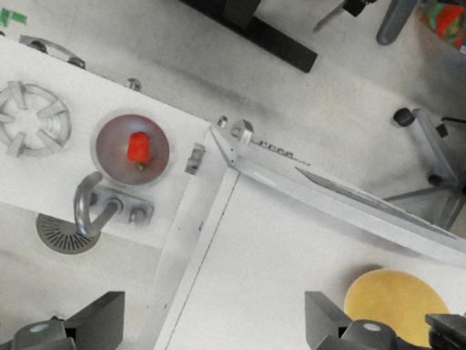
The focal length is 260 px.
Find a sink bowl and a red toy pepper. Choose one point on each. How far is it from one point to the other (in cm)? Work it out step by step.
Sink bowl: pixel (111, 139), depth ≈ 55.2 cm
Red toy pepper: pixel (142, 149), depth ≈ 54.9 cm
Difference across the image ≈ 6.9 cm
Depth difference = 55.2 - 54.9 = 0.3 cm
Straight-line distance = sqrt(difference across the image^2 + depth difference^2) = sqrt(6.9^2 + 0.3^2) = 6.9 cm
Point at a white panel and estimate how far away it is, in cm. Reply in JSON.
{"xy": [430, 239], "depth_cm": 14.5}
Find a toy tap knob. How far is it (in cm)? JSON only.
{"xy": [133, 218], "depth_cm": 50.5}
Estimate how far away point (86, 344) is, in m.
0.087
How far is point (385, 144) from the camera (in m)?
1.082
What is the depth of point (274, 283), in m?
0.200
